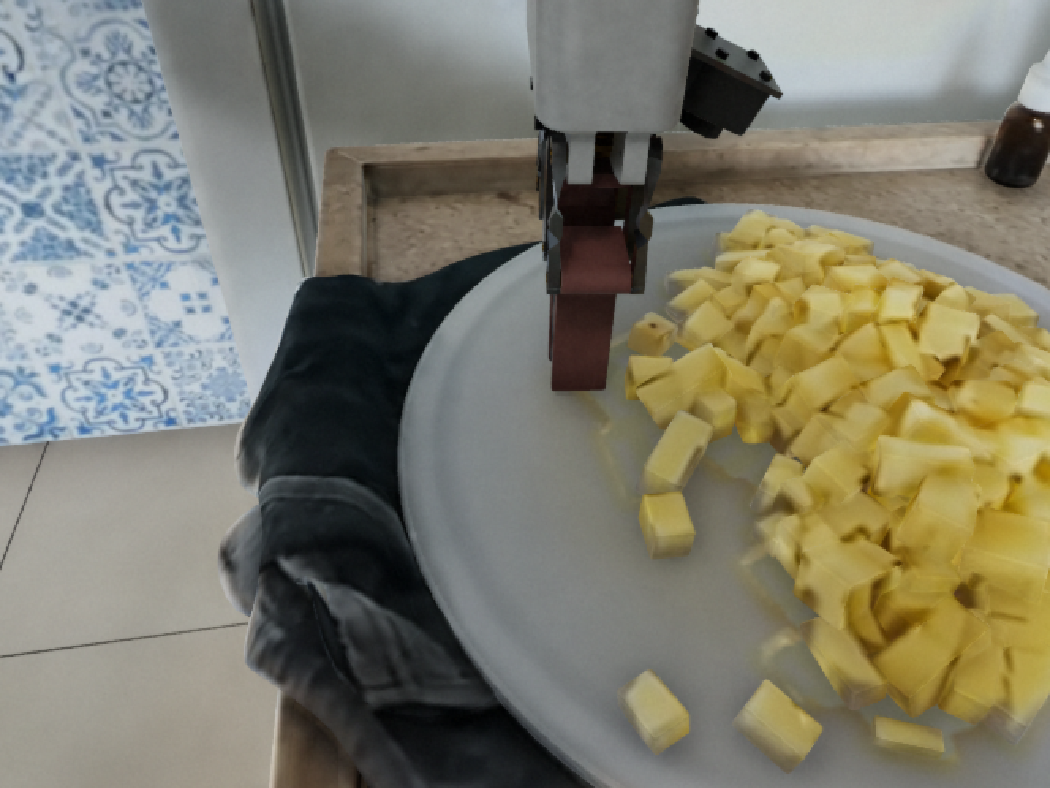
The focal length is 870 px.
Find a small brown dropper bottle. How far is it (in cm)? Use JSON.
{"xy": [1011, 146], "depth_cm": 49.5}
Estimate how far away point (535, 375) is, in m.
0.348
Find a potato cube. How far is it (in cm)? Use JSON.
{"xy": [653, 712], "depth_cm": 23.6}
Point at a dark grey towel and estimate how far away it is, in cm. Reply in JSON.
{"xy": [315, 553], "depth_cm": 25.6}
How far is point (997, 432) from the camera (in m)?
0.294
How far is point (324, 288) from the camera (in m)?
0.360
